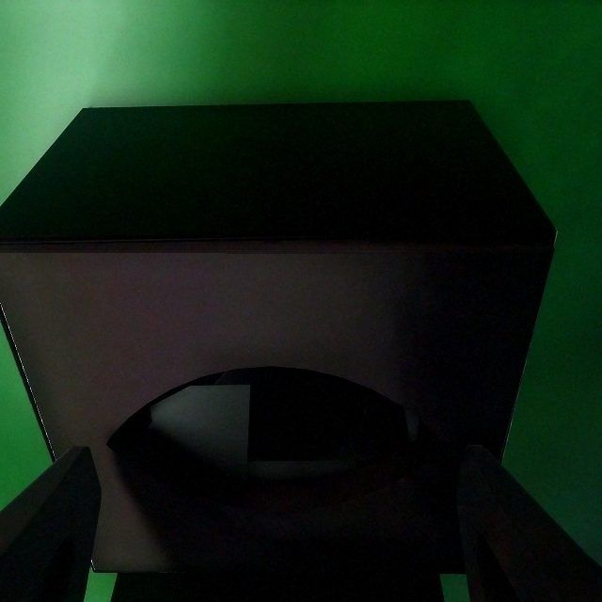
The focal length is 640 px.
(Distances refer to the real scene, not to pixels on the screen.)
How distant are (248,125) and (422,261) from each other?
0.060 meters

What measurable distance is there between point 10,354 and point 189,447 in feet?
0.300

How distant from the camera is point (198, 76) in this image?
0.493 feet

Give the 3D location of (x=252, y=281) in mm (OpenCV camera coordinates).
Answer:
(-8, -3, 103)

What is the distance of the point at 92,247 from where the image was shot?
0.101m

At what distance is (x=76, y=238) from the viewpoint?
101mm

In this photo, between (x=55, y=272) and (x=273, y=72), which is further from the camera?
(x=273, y=72)

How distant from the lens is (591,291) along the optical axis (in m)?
0.186

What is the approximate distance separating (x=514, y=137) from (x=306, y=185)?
7.1 cm

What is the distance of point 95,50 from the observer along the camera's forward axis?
0.147 metres

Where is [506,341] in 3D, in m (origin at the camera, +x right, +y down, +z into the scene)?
(0.035, 0.007, 0.109)

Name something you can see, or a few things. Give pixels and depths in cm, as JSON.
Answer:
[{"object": "black box", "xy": [424, 156], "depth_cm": 12.4}]

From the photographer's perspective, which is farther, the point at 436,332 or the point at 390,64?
the point at 390,64

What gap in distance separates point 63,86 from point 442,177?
3.70 inches

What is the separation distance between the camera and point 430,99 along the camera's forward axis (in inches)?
6.04

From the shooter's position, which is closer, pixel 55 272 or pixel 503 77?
pixel 55 272

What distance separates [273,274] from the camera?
102 millimetres

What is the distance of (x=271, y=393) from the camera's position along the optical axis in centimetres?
13.0
